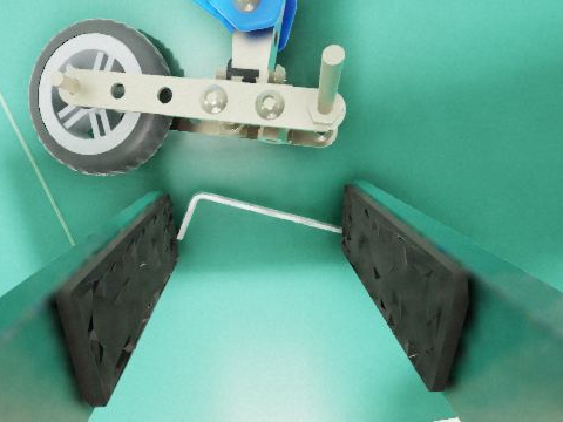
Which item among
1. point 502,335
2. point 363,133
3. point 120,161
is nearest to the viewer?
point 502,335

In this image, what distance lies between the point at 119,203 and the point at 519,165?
12.0 cm

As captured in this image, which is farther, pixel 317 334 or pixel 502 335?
pixel 317 334

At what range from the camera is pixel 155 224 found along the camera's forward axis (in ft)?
0.235

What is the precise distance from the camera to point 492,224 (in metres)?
0.100

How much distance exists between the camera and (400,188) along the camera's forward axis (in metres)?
0.093

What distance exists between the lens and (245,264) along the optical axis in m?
0.096

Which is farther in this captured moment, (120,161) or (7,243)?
(7,243)

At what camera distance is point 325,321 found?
107 mm

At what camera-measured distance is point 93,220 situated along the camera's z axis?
0.087 m

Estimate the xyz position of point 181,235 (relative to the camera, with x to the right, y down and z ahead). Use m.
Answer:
(-0.031, 0.007, 0.088)

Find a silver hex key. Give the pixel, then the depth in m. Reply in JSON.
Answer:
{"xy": [305, 222], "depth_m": 0.090}

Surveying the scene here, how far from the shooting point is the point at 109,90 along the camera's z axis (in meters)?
0.057

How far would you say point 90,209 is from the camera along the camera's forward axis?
0.280 ft

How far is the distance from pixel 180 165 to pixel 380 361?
0.102m

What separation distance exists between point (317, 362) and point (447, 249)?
84mm

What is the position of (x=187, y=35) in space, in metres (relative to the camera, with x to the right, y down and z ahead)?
(-0.024, -0.045, 0.073)

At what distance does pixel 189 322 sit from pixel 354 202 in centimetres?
7.1
